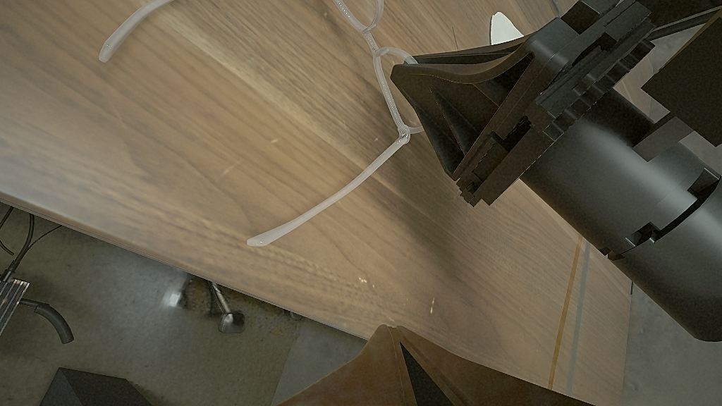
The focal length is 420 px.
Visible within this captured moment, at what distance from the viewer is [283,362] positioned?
125.5 centimetres

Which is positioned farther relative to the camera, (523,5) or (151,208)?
(523,5)

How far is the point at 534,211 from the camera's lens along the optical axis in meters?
0.492

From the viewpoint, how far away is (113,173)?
196mm

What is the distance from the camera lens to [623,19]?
169 mm

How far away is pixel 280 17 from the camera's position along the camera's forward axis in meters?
0.262

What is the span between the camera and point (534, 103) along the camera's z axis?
153 millimetres

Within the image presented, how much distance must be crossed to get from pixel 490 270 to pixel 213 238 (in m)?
0.289

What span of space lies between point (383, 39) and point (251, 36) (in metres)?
0.117

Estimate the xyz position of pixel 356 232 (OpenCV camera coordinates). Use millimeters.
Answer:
(-3, 21, 299)

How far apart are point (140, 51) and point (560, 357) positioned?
55.2 cm

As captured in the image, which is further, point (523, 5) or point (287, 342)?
point (287, 342)

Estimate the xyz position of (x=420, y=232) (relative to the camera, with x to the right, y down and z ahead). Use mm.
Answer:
(49, 24, 348)

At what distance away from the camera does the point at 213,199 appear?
0.229 meters

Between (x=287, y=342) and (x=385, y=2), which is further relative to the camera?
(x=287, y=342)

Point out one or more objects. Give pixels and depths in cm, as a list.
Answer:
- clear glasses [360, 10]: 26.4 cm

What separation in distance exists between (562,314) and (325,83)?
17.20 inches

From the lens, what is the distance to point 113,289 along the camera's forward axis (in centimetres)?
95.9
